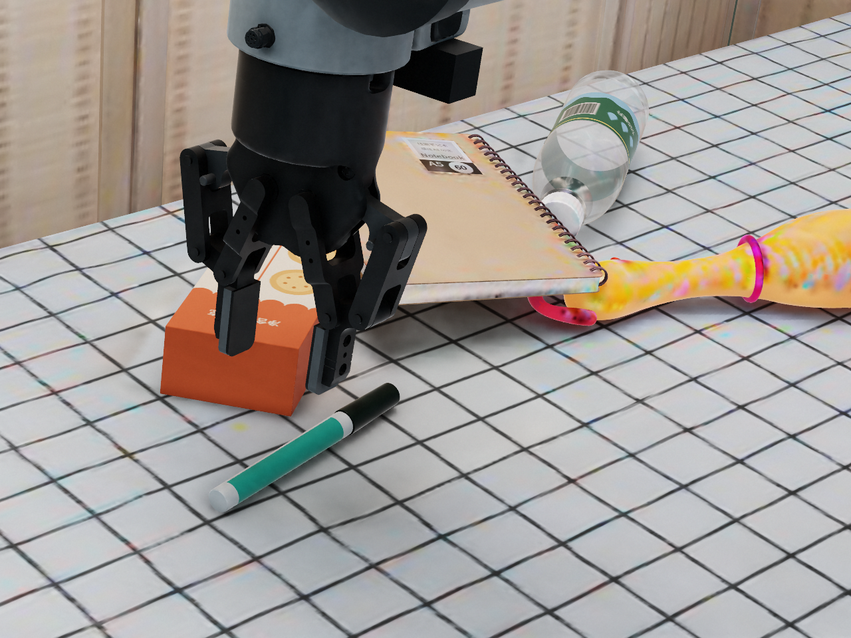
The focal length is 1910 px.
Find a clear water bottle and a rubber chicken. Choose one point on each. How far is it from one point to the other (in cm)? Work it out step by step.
Clear water bottle: pixel (581, 142), depth ≈ 130.3 cm
Rubber chicken: pixel (818, 270), depth ≈ 121.7 cm
Gap in the image plane ≈ 17.0 cm
Depth gap = 130.3 - 121.7 = 8.6 cm
Distance = √(gap in the image plane² + depth gap²) = √(17.0² + 8.6²) = 19.1 cm
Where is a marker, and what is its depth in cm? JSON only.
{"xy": [223, 491], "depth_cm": 98.5}
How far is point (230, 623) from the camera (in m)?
0.91
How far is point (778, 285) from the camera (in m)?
1.22
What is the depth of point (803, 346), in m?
1.21
